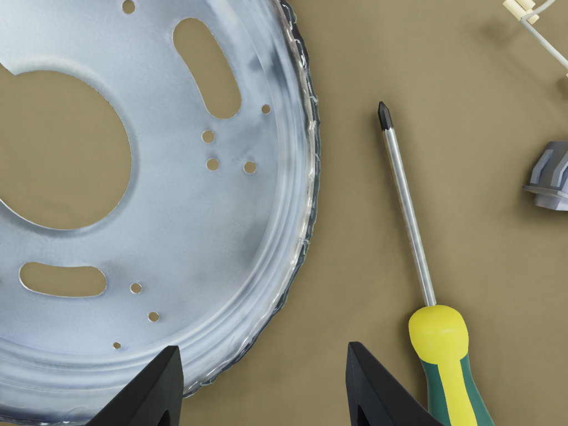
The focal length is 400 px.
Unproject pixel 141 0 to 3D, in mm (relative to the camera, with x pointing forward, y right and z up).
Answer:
(167, -59, 88)

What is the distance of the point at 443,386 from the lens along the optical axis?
0.178 metres

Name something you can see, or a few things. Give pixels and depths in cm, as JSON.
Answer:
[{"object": "white wires", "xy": [525, 15], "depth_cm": 14.9}]

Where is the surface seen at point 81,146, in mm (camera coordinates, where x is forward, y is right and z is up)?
(184, -93, 31)

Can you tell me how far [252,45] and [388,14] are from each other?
0.057 meters

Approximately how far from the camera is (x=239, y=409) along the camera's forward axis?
0.699ft

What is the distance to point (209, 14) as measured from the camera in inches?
6.56

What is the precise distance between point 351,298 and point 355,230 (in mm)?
34

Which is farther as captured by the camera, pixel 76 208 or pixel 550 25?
pixel 76 208

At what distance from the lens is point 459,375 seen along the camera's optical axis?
17.6 centimetres

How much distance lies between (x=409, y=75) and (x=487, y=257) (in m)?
0.091

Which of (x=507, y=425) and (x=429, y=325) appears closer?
(x=429, y=325)

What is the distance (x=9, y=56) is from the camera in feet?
0.573

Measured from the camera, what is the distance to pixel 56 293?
202 millimetres

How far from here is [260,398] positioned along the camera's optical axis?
0.692ft

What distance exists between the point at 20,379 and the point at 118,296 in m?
0.063

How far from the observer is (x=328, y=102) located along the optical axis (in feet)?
0.570

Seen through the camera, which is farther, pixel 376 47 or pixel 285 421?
pixel 285 421
